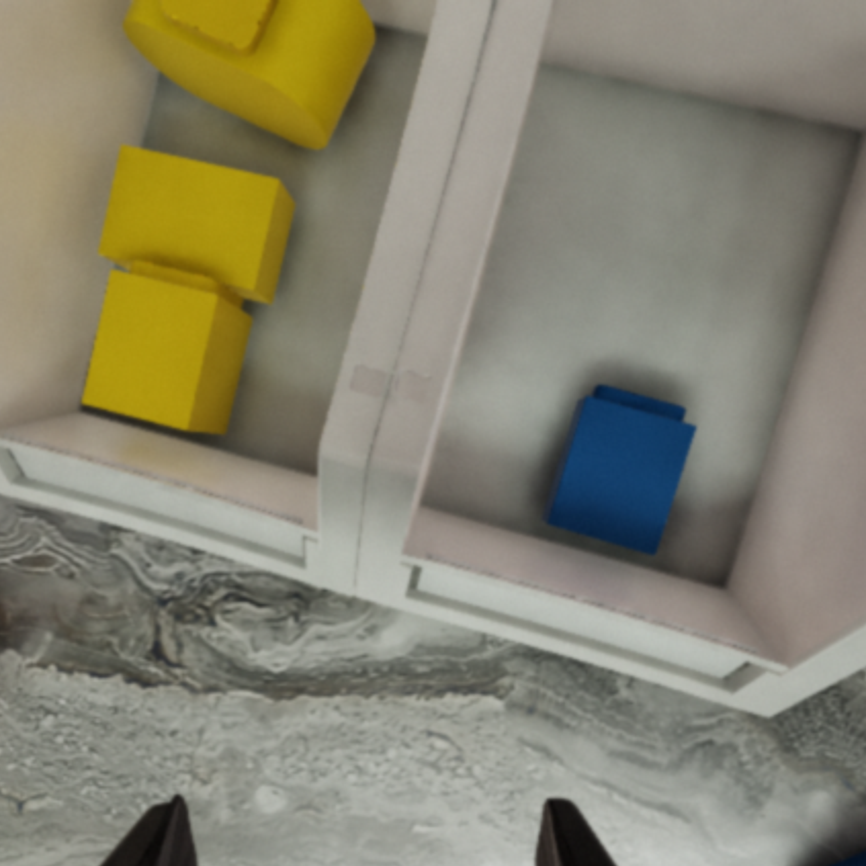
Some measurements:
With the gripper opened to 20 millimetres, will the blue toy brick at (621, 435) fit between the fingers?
No.
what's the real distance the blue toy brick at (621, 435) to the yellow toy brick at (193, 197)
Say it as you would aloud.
One hundred forty millimetres.
